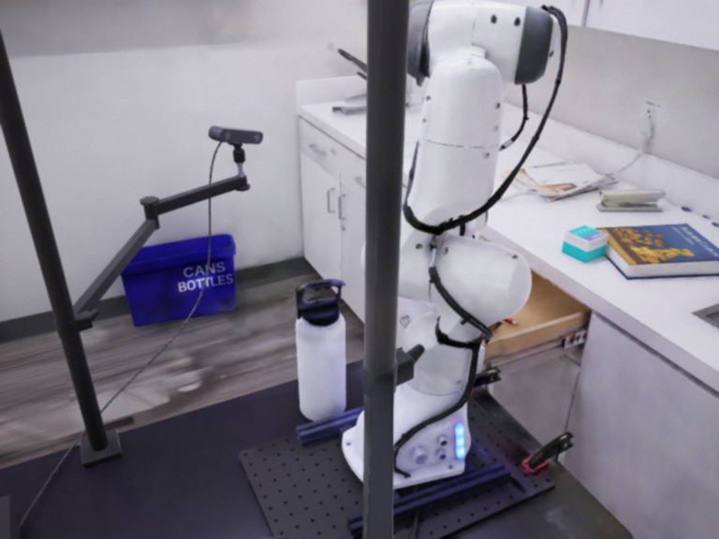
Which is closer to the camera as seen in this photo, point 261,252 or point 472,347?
point 472,347

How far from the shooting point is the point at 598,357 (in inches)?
54.11

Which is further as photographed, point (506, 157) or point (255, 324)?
point (255, 324)

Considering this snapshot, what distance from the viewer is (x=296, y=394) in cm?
123.1

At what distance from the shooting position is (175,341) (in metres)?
2.66

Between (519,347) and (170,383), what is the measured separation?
1545 mm

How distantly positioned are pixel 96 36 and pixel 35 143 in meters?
0.47

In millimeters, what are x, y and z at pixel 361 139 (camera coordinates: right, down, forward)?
(9, -485, 2308)

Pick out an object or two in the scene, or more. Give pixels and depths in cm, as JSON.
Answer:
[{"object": "cabinet door", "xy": [322, 244], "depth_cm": 283.1}, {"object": "envelope", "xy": [562, 172], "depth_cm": 192.6}, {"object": "book", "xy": [689, 258], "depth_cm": 139.4}, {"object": "white drinking bottle", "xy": [330, 397], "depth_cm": 113.3}]

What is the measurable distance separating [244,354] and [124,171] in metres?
0.91

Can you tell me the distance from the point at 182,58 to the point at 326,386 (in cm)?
182.5

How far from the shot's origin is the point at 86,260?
8.690ft

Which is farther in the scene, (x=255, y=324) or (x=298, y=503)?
(x=255, y=324)

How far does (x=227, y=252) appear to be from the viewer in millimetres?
2685

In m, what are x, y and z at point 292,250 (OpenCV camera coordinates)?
(-0.335, -0.096, 3.086)

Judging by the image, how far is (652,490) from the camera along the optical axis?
1315mm

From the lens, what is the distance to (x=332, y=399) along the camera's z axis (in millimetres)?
1138

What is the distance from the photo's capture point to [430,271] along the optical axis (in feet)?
2.73
